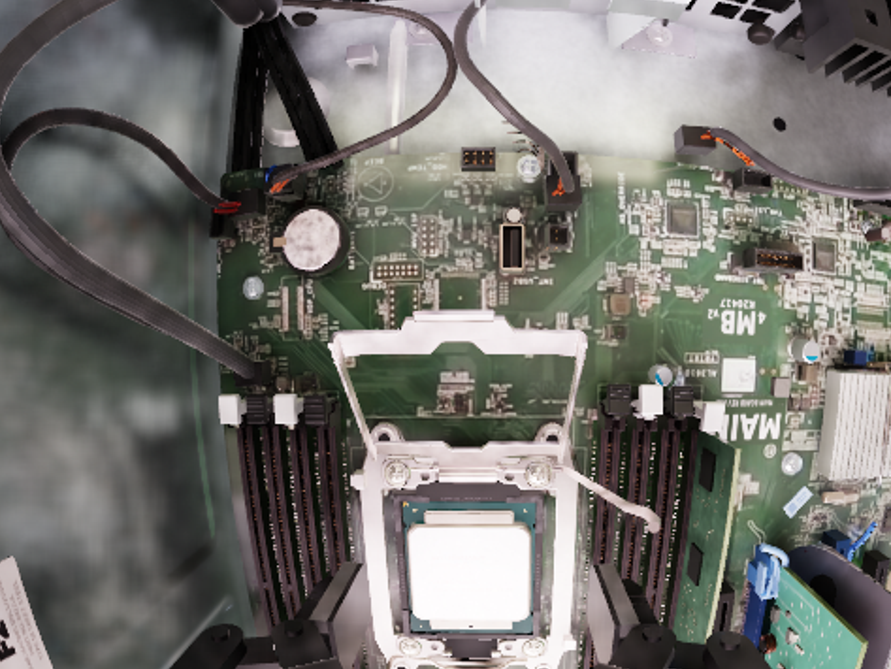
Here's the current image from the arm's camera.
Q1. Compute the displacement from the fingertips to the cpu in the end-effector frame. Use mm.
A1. 5 mm right, 9 mm down and 14 mm forward

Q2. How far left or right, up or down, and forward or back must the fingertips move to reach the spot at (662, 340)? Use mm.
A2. 61 mm right, 78 mm up and 24 mm forward

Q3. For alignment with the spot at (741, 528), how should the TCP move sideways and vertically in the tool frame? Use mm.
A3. 98 mm right and 8 mm up

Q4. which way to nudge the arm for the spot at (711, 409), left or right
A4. Right

